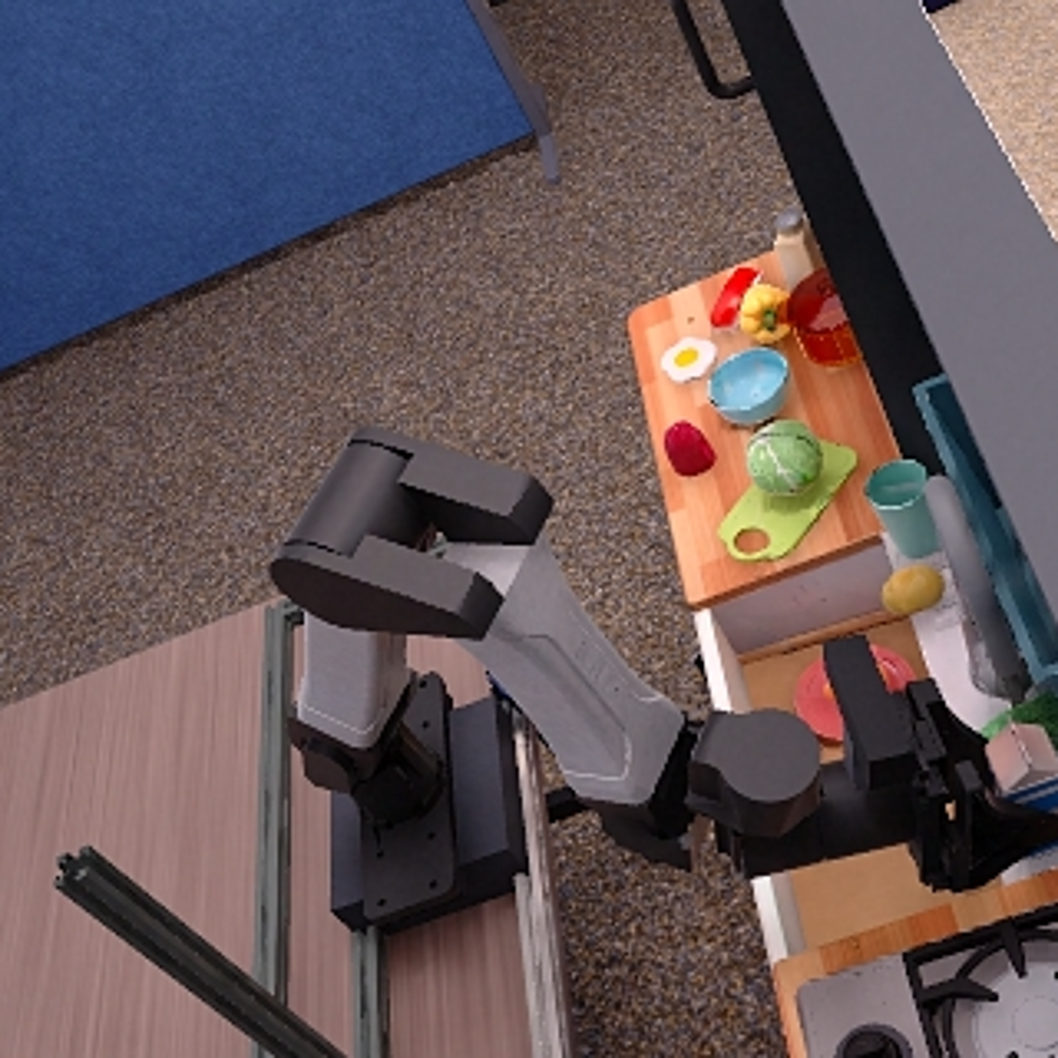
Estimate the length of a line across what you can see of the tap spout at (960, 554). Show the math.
Actual span ~ 13.1 cm
Edge pixels: (929, 476), (1009, 677)
Span in the image = sqrt((1009 - 929)**2 + (677 - 476)**2) = 216 px
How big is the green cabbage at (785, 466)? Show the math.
Actual span ~ 5.9 cm
Edge pixels: (785, 420), (785, 495)
Span in the image = 495 - 420 = 75 px
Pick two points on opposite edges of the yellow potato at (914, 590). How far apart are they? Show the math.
Actual span ~ 4.5 cm
Edge pixels: (882, 590), (945, 590)
Span in the image = 945 - 882 = 63 px
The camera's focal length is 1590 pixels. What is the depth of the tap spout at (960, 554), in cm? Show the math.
Depth = focal length * actual span / span in the image = 1590 * 13.1 / 216 = 96.4 cm
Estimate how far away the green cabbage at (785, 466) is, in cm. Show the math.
Depth = focal length * actual span / span in the image = 1590 * 5.9 / 75 = 125.1 cm
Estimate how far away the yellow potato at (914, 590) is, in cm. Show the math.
Depth = focal length * actual span / span in the image = 1590 * 4.5 / 63 = 113.6 cm
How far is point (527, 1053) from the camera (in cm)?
105.6
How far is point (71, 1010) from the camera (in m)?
1.24
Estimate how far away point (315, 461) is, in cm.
249.9
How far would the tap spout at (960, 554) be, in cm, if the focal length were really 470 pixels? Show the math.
Depth = focal length * actual span / span in the image = 470 * 13.1 / 216 = 28.5 cm
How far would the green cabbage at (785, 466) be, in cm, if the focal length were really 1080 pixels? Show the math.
Depth = focal length * actual span / span in the image = 1080 * 5.9 / 75 = 85.0 cm
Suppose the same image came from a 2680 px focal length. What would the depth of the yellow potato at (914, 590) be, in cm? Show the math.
Depth = focal length * actual span / span in the image = 2680 * 4.5 / 63 = 191.4 cm
